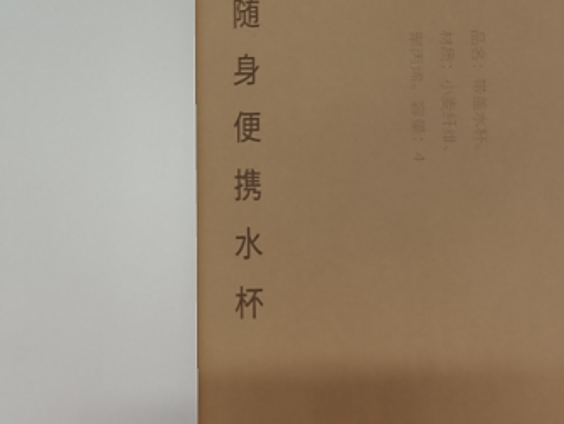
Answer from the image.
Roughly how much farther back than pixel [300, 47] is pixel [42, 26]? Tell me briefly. It's 0.071 meters deeper.
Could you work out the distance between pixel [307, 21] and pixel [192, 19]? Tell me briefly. ~0.073 meters
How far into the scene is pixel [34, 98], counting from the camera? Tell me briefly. Close to 0.227 meters.
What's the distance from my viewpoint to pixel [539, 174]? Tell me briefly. The depth is 0.152 meters.
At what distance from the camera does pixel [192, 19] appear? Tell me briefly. 0.226 meters from the camera.
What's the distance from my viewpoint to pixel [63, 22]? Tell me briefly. Approximately 0.228 meters.
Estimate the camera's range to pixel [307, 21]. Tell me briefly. Maybe 0.158 meters.
